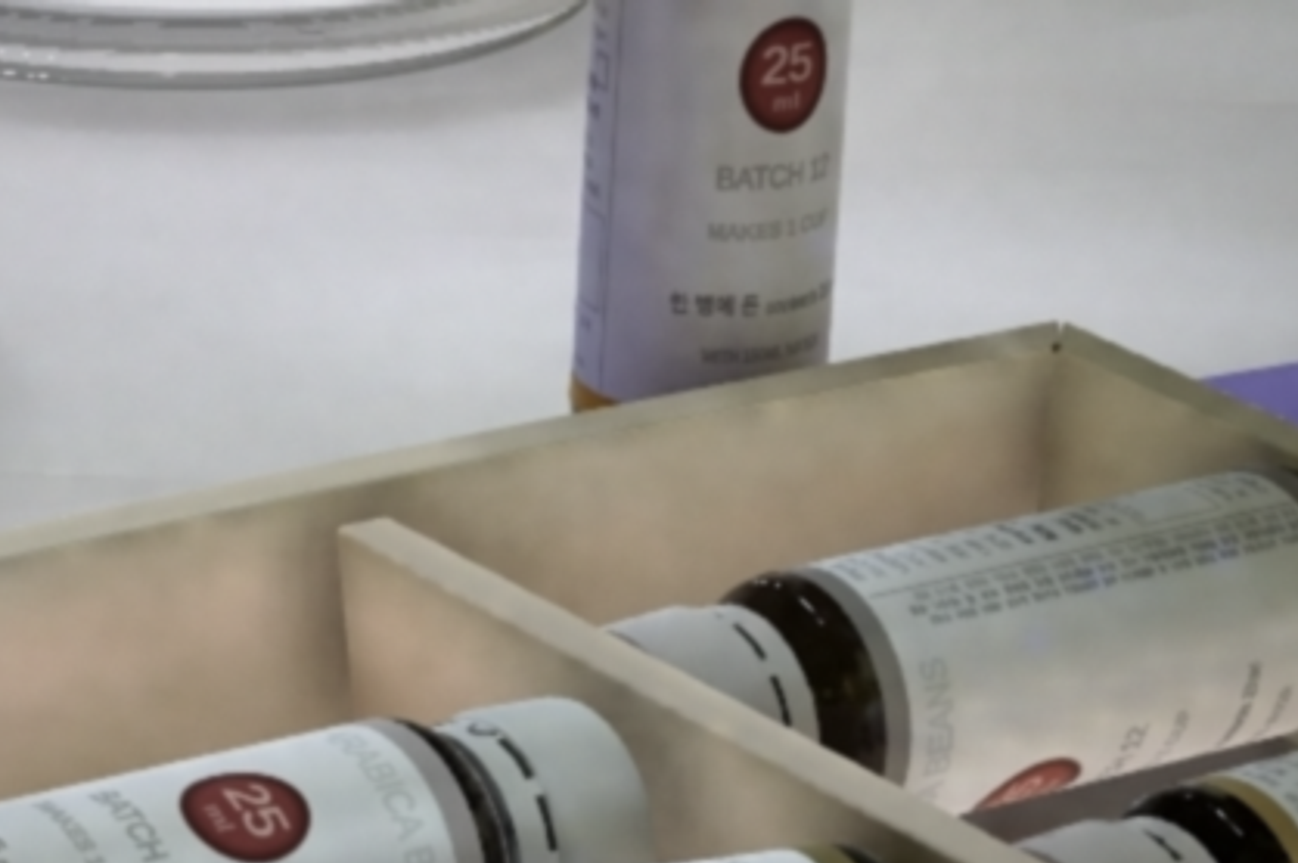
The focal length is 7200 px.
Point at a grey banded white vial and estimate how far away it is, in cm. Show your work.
Pixel: (967, 644)
Endpoints: (1028, 515), (1089, 782)
Span in the image = √((1089 − 1028)² + (782 − 515)²) = 274 px
True span ≈ 2.4 cm
Distance from the camera = focal length × true span / span in the image = 7200 × 2.4 / 274 = 63.1 cm
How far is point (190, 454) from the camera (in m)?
0.717
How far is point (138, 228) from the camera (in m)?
0.784
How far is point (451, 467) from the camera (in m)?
0.631
